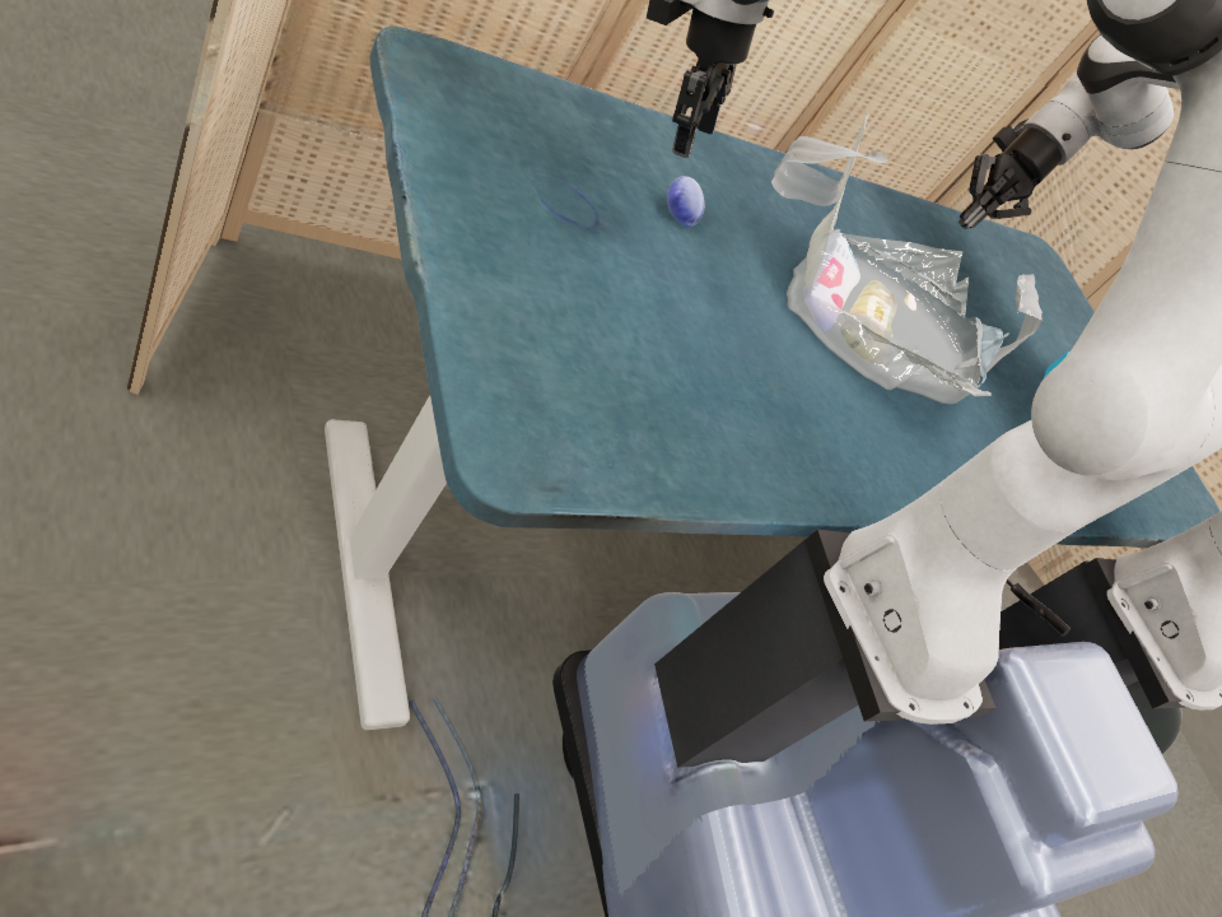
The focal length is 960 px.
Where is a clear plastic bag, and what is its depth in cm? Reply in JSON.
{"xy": [931, 335], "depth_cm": 145.3}
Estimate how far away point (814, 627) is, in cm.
103.2
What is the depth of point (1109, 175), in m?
2.118
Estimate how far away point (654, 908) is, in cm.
122.6
